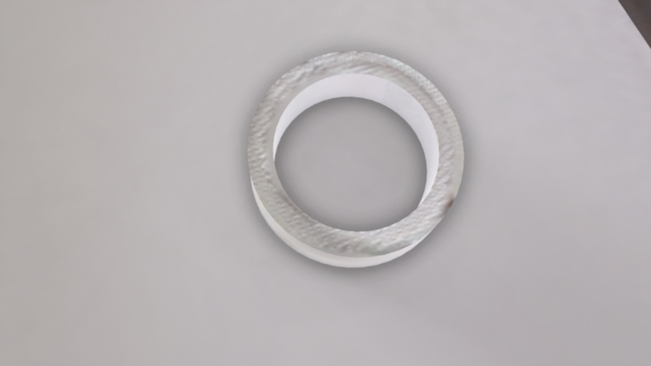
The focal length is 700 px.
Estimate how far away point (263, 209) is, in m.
0.160
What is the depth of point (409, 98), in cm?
16.6
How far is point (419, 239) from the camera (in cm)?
15.6
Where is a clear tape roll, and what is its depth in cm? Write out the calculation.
Pixel: (366, 73)
Edge pixels: (275, 234), (429, 80)
Apparent size = √((429 - 275)² + (234 - 80)²) = 218 px
True size ≈ 5.1 cm
Depth = focal length · true size / apparent size = 700 · 5.1 / 218 = 16.4 cm
